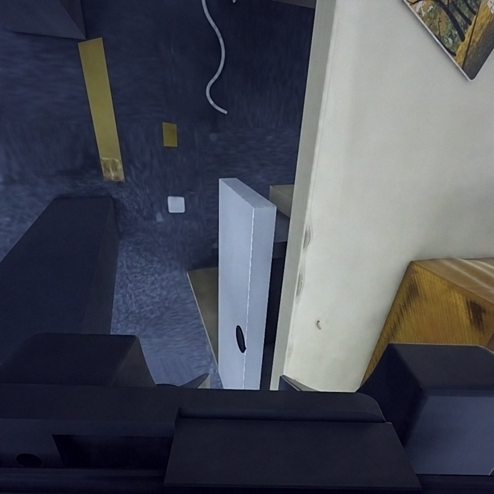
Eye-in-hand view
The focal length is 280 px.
### Is the spot at (78, 290) left or right of the gripper, and by how much? Give it in cm. Tell me briefly.
My estimate is 22.8 cm to the left.

### Please find the distance between the spot at (353, 294) and the gripper's fingertips. Give it in cm. Tell me briefly.
9.6 cm from the fingertips.

### Looking at the image, is the spot at (261, 339) situated on the gripper's left or right? Tell me briefly.
For the spot at (261, 339), it's right.

### how far till the fingertips are even with the spot at (78, 290)
Give it in cm. Tell me briefly.
22.0 cm ahead.

### How much does the wrist need to advance for the fingertips to be even with the spot at (261, 339)? Give it in cm. Tell me briefly.
The spot at (261, 339) is 5.5 cm ahead.

